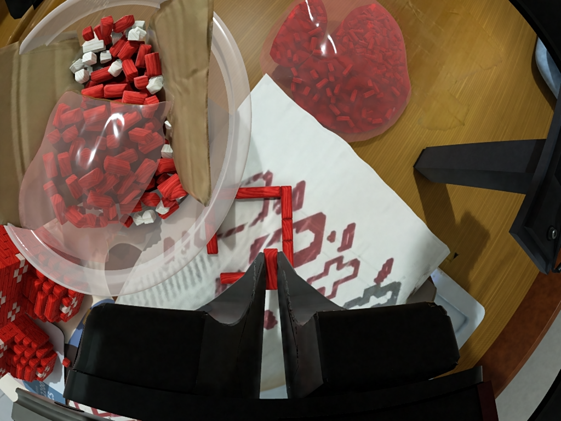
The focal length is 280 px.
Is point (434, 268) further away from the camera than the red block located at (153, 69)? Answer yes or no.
Yes.
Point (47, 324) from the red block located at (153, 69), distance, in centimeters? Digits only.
26.4
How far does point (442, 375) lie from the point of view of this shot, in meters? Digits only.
0.641
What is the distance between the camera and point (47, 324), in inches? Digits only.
8.1
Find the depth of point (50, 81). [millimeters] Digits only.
133
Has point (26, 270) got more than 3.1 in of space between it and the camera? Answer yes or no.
Yes.
